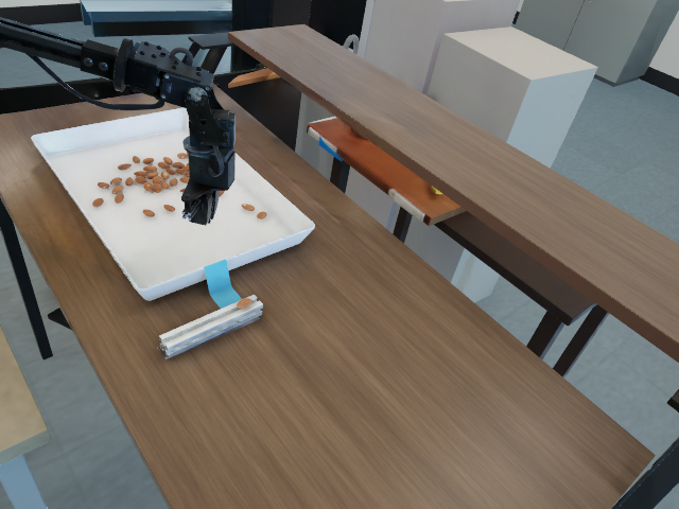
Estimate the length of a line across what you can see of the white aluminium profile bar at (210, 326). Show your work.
True size ≈ 12.6 cm
Edge pixels: (158, 349), (262, 304)
Size in pixels = √((262 − 158)² + (349 − 304)²) = 113 px
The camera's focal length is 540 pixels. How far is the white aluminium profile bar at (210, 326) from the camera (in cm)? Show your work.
Depth = focal length × true size / size in pixels = 540 × 12.6 / 113 = 60.2 cm
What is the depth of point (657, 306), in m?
0.607
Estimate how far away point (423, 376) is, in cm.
61.7
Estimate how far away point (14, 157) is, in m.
0.814
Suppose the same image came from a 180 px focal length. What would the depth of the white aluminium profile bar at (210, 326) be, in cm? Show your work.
Depth = focal length × true size / size in pixels = 180 × 12.6 / 113 = 20.1 cm
